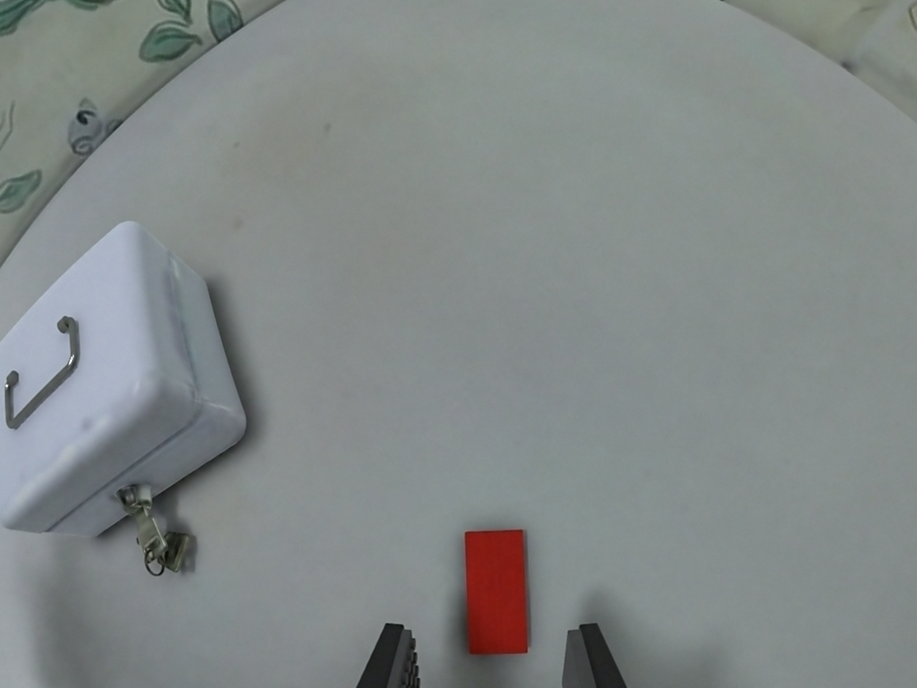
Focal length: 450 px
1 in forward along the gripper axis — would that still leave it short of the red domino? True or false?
true
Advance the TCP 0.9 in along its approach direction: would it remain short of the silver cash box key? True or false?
true
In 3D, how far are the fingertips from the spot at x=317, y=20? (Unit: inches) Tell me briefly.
It's 16.4 in.
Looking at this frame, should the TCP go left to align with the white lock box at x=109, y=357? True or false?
true
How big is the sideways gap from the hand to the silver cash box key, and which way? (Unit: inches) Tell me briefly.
About 5.3 in to the left, I think.
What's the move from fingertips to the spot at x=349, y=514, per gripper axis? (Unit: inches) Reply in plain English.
2.0 in to the left, 0.5 in up and 2.3 in forward in the hand's frame.
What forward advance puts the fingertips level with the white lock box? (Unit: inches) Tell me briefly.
The white lock box is 0.9 in ahead.
